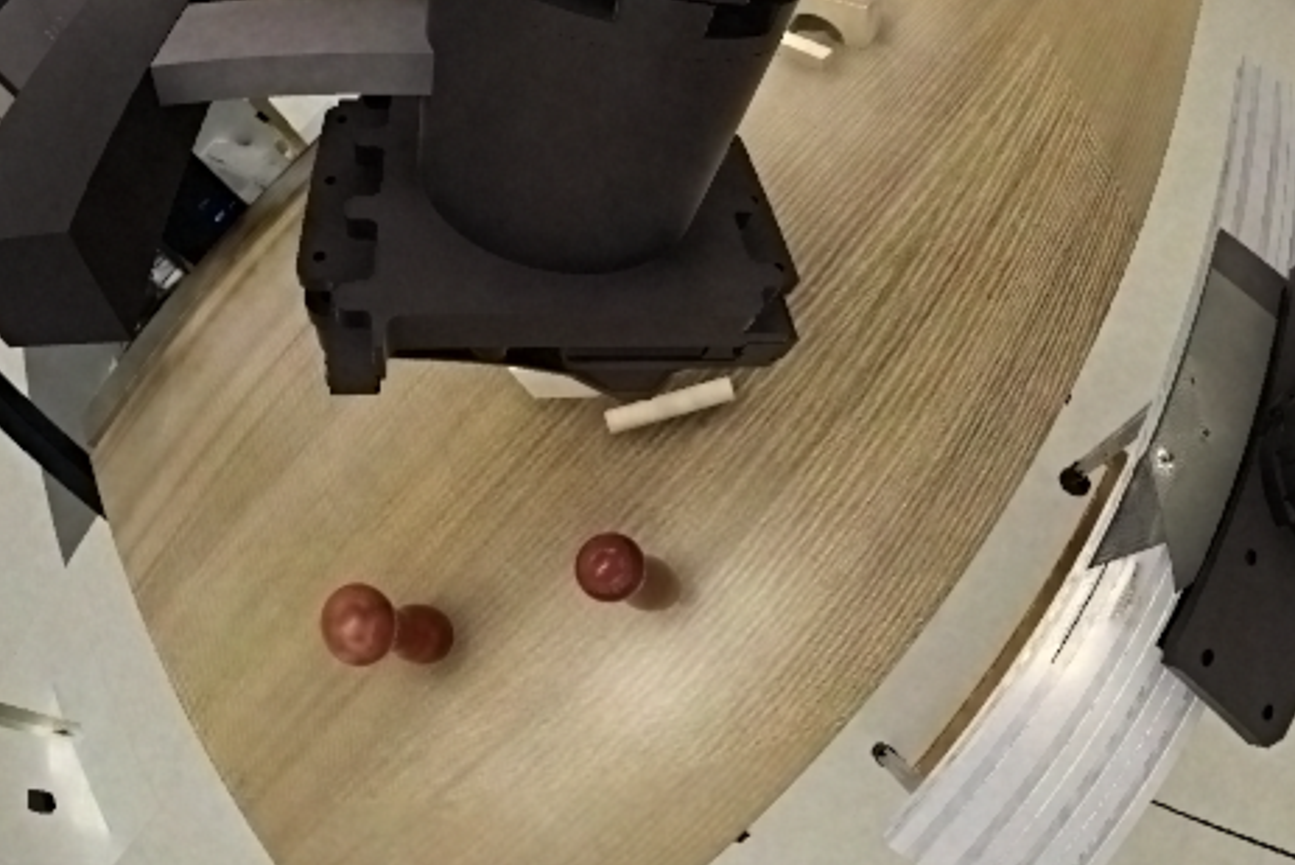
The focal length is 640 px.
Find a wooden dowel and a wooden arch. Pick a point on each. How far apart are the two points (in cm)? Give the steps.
Wooden dowel: at (630, 412), depth: about 23.6 cm
Wooden arch: at (860, 29), depth: about 28.1 cm
Difference across the image: about 23.2 cm
Depth difference = 28.1 - 23.6 = 4.5 cm
Straight-line distance = sqrt(difference across the image^2 + depth difference^2) = sqrt(23.2^2 + 4.5^2) = 23.6 cm
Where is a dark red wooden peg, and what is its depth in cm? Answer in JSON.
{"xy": [605, 572], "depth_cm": 15.2}
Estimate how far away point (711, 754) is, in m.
0.19
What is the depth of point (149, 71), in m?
0.07
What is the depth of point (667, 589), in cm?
19.0
